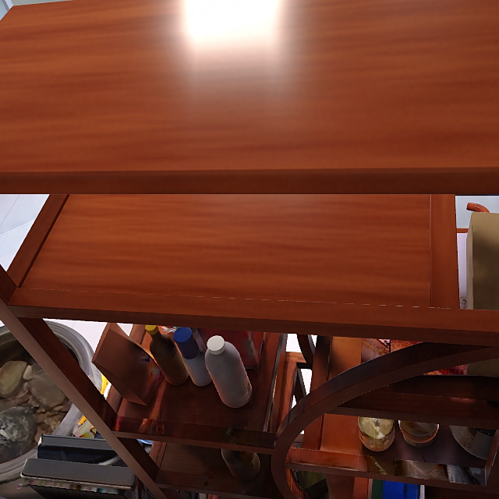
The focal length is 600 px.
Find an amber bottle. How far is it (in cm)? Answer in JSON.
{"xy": [166, 355], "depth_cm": 106.1}
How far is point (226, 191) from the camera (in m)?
0.547
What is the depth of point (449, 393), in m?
0.838
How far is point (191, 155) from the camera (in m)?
0.552
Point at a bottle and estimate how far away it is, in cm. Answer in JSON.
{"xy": [238, 384], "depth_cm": 103.0}
